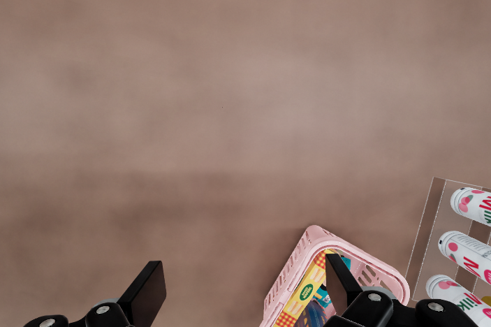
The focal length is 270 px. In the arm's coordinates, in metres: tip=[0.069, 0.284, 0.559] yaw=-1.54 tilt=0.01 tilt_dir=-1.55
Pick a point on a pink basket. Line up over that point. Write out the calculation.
Pink basket: pixel (271, 312)
Spot straight below the gripper: (252, 167)
Gap right in the picture ≈ 0.021 m
Gap up in the picture ≈ -0.255 m
Picture right, in the arm's axes = (cos(yaw), sin(yaw)) = (cos(-1.54), sin(-1.54)) = (0.031, -1.000)
Picture up, in the arm's axes = (-sin(yaw), cos(yaw)) = (1.000, 0.031)
Move = gap right · picture right + gap up · picture up = 0.021 · (0.031, -1.000) + (-0.255) · (1.000, 0.031) = (-0.254, -0.029) m
New position = tip + move = (0.069, 0.284) + (-0.254, -0.029) = (-0.185, 0.255) m
Distance to move = √((-0.254)² + (-0.029)²) = 0.256 m
Lined up before moving (within 0.02 m)? 0.256 ≥ 0.02, so no
